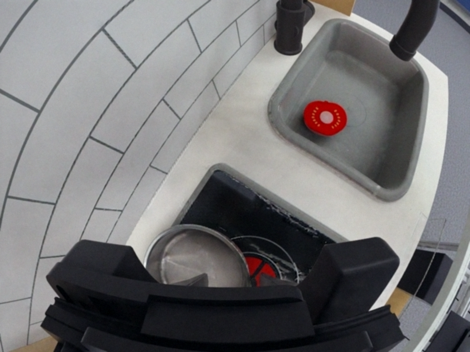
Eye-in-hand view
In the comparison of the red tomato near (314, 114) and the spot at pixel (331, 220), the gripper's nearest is the spot at pixel (331, 220).
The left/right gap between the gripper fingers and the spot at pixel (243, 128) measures 1.0 cm right.
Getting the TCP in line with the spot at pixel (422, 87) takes 26.4 cm right and 17.4 cm up.
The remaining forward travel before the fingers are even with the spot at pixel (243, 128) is 10.2 cm.
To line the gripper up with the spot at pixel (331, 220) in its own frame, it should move 9.1 cm right and 2.2 cm up.
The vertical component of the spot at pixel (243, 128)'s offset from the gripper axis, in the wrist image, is 9.5 cm up.
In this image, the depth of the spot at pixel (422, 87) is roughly 17.8 cm.
